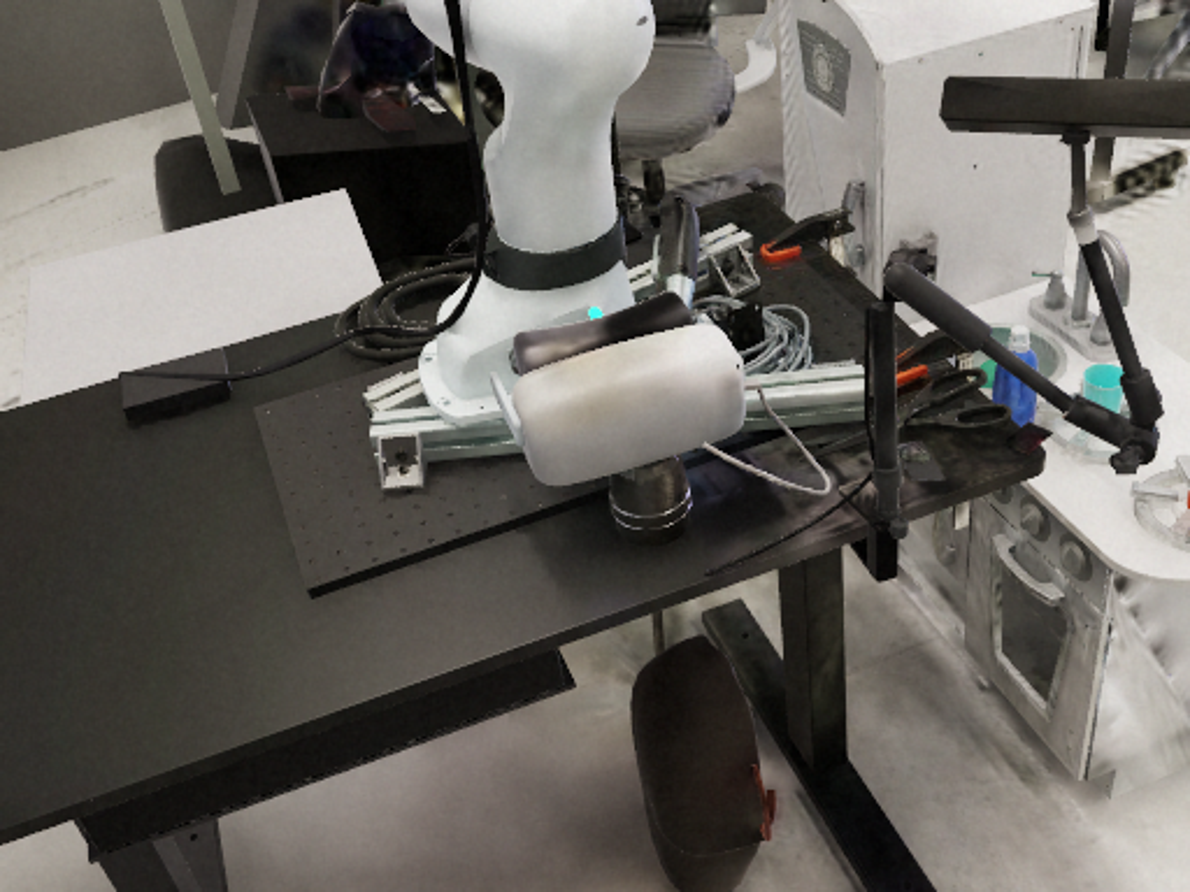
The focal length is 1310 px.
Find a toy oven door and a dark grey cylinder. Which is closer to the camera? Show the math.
Toy oven door: pixel (1049, 635), depth ≈ 159.7 cm
Dark grey cylinder: pixel (649, 491), depth ≈ 108.4 cm
Compare the depths: 108.4 < 159.7
Answer: dark grey cylinder
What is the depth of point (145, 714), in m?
1.05
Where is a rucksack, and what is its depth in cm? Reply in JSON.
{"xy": [703, 790], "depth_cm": 145.9}
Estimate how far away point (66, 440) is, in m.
1.37
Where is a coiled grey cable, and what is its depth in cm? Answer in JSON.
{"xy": [770, 342], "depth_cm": 128.2}
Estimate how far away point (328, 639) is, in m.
1.09
